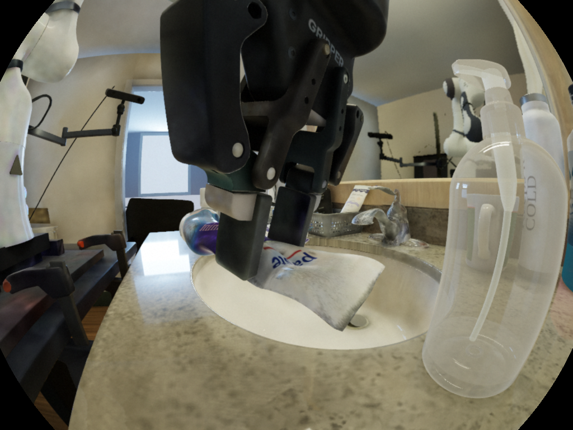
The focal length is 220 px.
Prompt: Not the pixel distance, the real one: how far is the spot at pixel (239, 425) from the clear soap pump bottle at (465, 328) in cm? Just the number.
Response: 11.3

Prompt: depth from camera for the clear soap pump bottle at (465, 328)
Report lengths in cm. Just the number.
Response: 6.6

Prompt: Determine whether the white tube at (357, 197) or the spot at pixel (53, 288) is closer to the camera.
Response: spot at pixel (53, 288)

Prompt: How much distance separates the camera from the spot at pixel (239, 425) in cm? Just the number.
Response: 6.5

